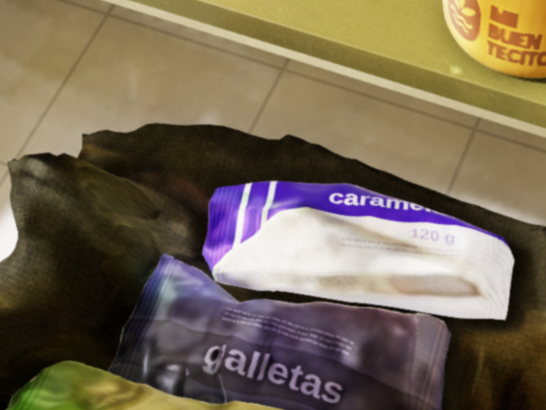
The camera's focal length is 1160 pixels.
How far off is point (x=44, y=331) from whoever took this picture?

about 0.772 meters

Let me know the depth of point (x=208, y=346).

about 0.761 meters

What's the depth to point (x=180, y=272)?

about 0.813 meters

What's the straight distance from point (x=208, y=346) over to point (x=93, y=190)?

about 0.141 meters

Length of the straight line joining point (x=430, y=293) and point (x=44, y=331)?

about 0.257 meters

In the actual world, point (x=384, y=201) is how far from point (x=415, y=277)?

about 0.070 meters

Estimate how far from the lens point (x=384, y=201) is.

about 0.805 meters

How far back from the lens is point (x=93, y=190)?

about 0.810 meters

